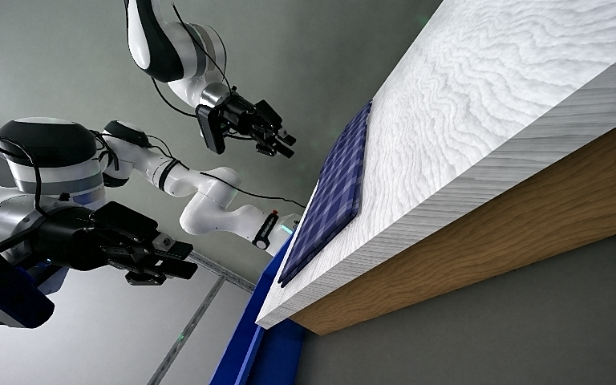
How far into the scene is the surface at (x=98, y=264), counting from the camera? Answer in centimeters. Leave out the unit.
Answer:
28.8
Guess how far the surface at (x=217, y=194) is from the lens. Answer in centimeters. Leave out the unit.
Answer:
69.5
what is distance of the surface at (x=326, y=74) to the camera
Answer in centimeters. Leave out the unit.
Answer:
63.2
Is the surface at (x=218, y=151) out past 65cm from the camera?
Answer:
No.
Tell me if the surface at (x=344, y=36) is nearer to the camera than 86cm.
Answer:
Yes.
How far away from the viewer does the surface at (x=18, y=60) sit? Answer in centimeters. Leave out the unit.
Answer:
86.5
